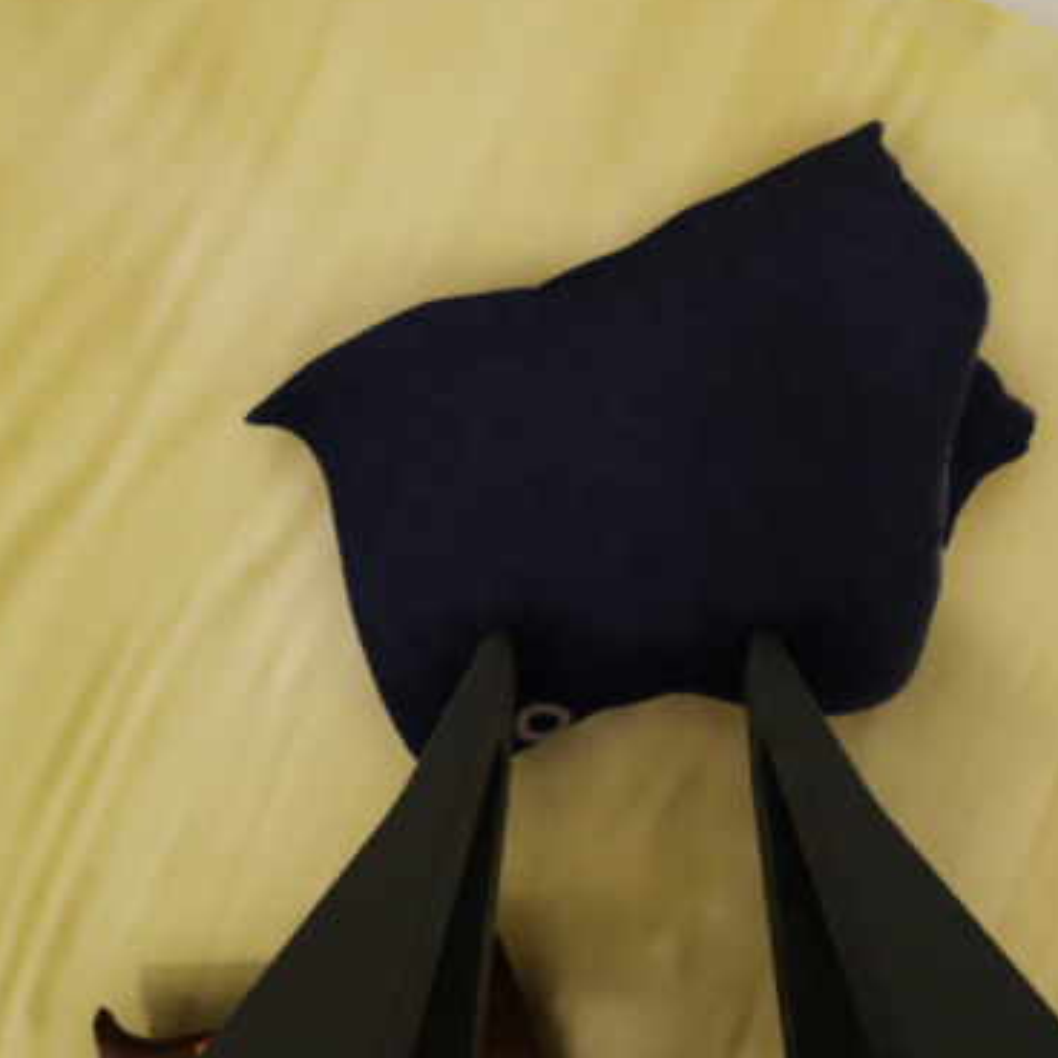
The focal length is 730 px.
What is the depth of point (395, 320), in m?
0.117
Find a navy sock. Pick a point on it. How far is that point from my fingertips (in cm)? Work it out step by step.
Where the fingertips would meet: at (630, 658), depth ~ 12.0 cm
Navy sock: at (582, 421), depth ~ 12.2 cm
Forward = object depth - fingertip depth = 12.2 - 12.0 = 0.2 cm
Right of the fingertips ~ -0.8 cm
Down from the fingertips ~ -3.8 cm
Total distance = sqrt(forward**2 + right**2 + down**2) = sqrt(0.2**2 + (-0.8)**2 + (-3.8)**2) = 3.9 cm
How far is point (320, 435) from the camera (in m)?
0.126
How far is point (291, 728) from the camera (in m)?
0.145
